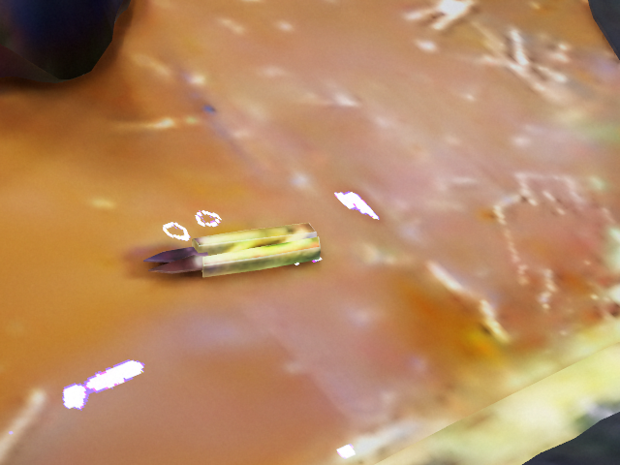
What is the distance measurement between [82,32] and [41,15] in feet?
0.132

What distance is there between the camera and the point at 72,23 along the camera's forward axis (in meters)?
1.409

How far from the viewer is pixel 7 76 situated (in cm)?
141.9

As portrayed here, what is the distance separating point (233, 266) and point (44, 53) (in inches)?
8.26

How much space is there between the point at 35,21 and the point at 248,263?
0.222 m

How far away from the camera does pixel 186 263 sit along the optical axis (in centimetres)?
129.2

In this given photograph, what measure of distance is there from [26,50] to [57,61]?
0.107 feet

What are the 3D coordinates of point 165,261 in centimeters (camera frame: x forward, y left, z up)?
(129.6, 8.6, -1.7)

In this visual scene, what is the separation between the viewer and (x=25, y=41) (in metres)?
1.377

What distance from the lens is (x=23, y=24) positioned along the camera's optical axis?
1372 mm

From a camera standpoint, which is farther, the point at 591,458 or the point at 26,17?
the point at 26,17

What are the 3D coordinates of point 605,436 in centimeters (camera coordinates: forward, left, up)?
(120.4, -16.3, -11.2)

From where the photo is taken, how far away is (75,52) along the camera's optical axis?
1.417 meters

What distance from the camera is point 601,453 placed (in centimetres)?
118.8

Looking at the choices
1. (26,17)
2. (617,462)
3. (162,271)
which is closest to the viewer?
(617,462)

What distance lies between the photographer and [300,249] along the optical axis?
4.277 feet

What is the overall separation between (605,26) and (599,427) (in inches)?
15.17

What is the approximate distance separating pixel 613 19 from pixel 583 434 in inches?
15.59

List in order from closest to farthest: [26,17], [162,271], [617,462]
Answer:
[617,462] → [162,271] → [26,17]

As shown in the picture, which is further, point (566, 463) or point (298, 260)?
point (298, 260)

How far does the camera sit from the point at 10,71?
1.412m

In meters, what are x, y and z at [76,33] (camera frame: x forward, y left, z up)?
(1.414, 0.152, 0.129)

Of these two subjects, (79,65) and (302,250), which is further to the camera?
(79,65)
